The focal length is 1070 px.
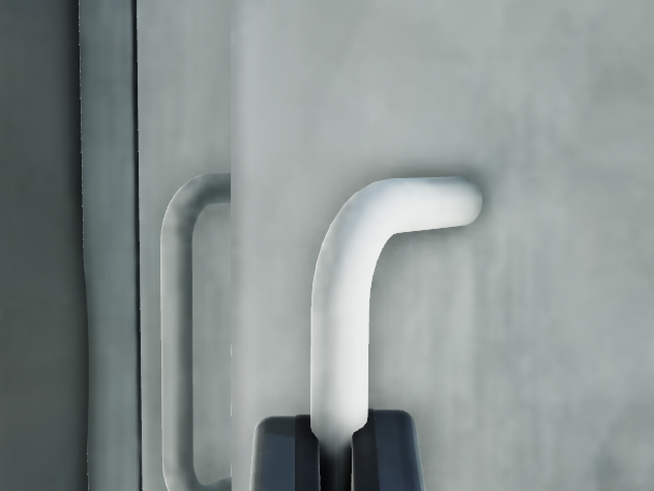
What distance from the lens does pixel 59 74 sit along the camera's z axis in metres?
0.255

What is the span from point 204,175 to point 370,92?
76mm

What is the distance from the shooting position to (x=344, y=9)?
14.3 cm

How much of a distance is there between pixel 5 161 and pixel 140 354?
5.5cm

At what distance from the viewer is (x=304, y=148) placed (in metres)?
0.148

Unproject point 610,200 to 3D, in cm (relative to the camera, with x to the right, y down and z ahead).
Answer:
(3.3, -0.5, 12.5)

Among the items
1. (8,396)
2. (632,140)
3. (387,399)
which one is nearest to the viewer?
(632,140)

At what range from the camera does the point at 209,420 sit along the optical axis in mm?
242

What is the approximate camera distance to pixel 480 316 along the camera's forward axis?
135mm

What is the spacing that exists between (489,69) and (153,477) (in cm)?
15.5

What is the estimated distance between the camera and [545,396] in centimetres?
13.1

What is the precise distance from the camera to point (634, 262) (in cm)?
12.3

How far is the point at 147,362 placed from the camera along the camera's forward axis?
251 millimetres

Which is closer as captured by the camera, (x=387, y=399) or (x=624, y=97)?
(x=624, y=97)

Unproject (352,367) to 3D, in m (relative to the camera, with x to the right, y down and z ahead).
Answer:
(0.003, 0.013, 0.112)

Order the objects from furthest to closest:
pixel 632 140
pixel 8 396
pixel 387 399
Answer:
1. pixel 8 396
2. pixel 387 399
3. pixel 632 140

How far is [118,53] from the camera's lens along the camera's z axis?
0.822ft

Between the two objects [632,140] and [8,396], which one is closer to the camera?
[632,140]

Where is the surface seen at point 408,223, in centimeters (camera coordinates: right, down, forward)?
(0.9, -0.2, 12.0)

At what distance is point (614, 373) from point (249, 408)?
0.056m

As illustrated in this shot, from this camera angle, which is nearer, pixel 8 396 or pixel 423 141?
pixel 423 141
